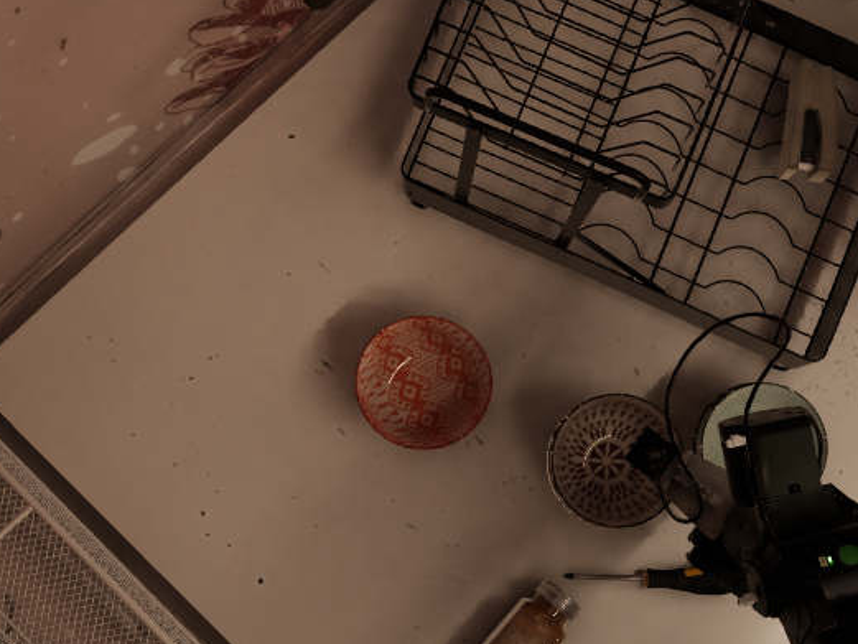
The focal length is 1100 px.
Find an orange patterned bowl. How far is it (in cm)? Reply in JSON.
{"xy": [429, 397], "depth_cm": 98.9}
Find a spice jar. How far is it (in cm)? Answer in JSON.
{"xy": [534, 616], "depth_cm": 94.6}
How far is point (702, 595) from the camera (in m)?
1.008
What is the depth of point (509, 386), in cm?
100.6
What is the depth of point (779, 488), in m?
0.716
